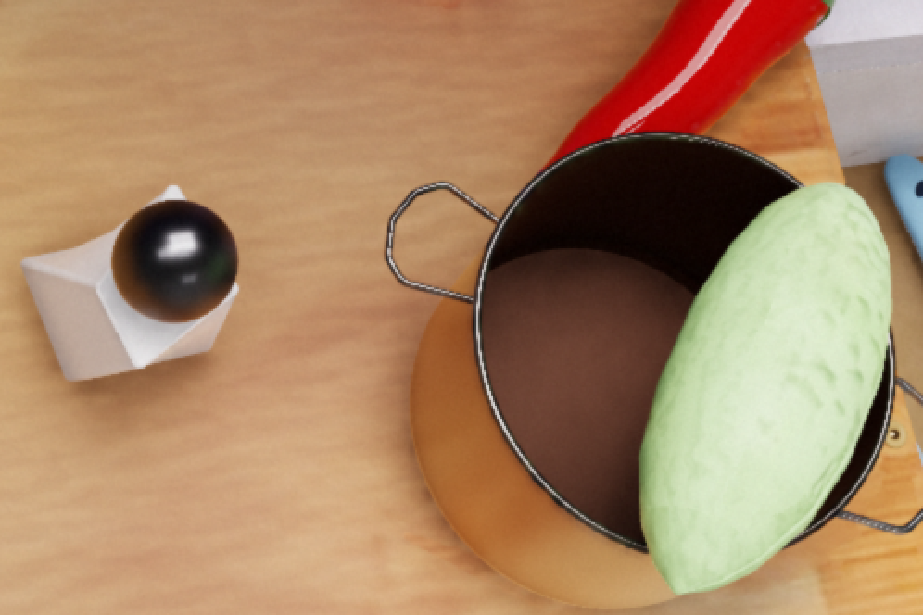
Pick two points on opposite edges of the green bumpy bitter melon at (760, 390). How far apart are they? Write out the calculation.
Actual span ≈ 4.3 cm
Endpoints: (671, 352), (861, 433)
Span in the image = √((861 − 671)² + (433 − 352)²) = 207 px
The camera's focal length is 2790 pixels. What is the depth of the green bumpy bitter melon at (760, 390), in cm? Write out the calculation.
Distance = focal length × actual span / span in the image = 2790 × 4.3 / 207 = 58.0 cm
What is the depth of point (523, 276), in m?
0.674
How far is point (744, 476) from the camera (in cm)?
56.8
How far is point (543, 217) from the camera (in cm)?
65.6
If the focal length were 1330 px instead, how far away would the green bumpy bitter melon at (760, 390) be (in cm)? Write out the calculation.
Distance = focal length × actual span / span in the image = 1330 × 4.3 / 207 = 27.6 cm
